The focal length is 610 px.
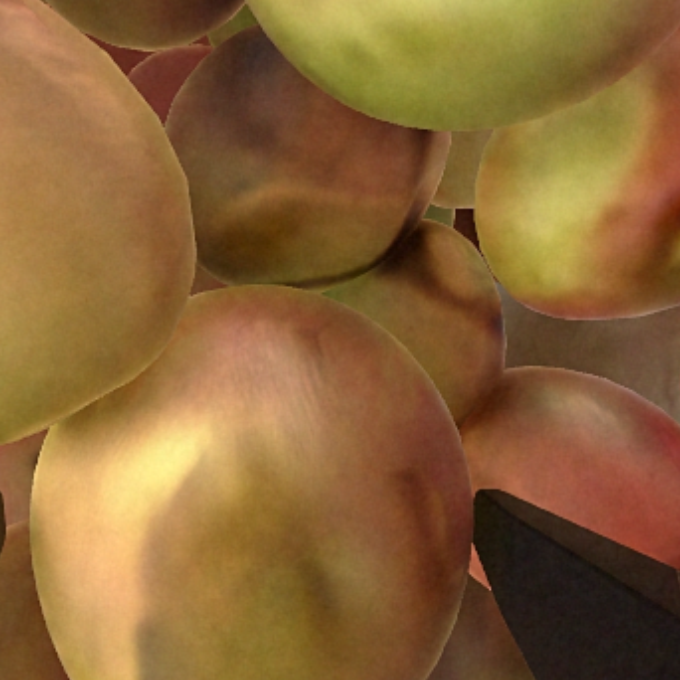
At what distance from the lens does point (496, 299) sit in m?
0.164

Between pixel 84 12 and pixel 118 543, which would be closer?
pixel 118 543

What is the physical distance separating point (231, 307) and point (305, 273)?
52mm

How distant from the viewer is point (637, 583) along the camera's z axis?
0.084 m

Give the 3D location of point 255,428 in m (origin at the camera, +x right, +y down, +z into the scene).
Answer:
(-0.012, 0.012, 0.084)

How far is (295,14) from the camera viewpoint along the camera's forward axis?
0.086m

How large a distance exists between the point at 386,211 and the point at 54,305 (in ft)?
0.316

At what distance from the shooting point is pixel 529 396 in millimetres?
158

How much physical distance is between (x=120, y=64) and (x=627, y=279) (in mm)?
206

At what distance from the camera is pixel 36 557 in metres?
0.092

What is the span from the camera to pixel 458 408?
0.161 metres

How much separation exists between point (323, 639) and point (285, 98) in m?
0.103

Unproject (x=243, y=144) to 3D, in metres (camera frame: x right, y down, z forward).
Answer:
(-0.022, -0.044, 0.131)

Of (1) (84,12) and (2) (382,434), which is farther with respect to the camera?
(1) (84,12)

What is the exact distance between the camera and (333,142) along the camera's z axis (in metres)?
0.130

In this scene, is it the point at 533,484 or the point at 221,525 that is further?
the point at 533,484

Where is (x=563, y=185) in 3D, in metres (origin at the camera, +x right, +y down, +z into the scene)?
(0.042, -0.031, 0.127)

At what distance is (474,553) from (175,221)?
0.126m

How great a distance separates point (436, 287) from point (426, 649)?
85mm

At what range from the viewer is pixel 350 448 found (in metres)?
0.089

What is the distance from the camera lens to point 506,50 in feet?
0.267
